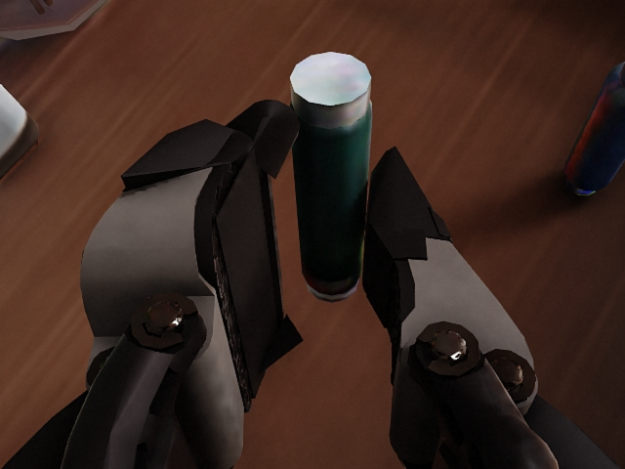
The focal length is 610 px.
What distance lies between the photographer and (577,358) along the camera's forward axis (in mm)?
186

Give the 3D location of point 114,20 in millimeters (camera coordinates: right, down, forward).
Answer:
(-87, -94, 268)

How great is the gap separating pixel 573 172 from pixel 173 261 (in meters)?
0.15

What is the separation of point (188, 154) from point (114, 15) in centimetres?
20.9

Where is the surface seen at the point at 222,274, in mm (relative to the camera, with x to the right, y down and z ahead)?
(-14, 6, 95)

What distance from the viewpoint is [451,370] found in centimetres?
8.2

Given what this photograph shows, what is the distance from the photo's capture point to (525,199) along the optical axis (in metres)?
0.21

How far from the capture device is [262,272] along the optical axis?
11.5 centimetres

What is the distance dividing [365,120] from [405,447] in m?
0.06

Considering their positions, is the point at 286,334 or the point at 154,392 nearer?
the point at 154,392

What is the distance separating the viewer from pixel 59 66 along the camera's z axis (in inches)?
10.31

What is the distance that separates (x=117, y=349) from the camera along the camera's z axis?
77mm

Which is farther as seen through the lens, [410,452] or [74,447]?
[410,452]

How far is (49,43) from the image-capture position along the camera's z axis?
268mm

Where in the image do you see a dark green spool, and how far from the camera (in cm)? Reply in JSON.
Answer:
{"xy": [316, 162], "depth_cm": 11.4}

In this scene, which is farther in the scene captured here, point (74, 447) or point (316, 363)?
point (316, 363)

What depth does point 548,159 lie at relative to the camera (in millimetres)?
213

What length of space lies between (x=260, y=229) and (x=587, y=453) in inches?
2.44
